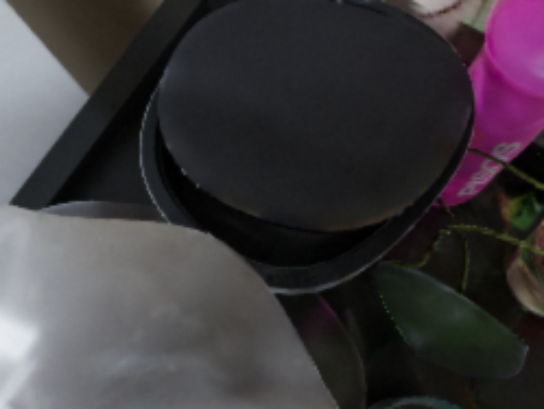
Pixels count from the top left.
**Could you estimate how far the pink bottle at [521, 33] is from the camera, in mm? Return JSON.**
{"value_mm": 234}

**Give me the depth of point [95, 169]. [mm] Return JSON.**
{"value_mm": 461}

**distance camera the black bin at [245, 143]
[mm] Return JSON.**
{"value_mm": 261}

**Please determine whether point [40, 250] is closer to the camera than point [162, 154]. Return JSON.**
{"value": true}

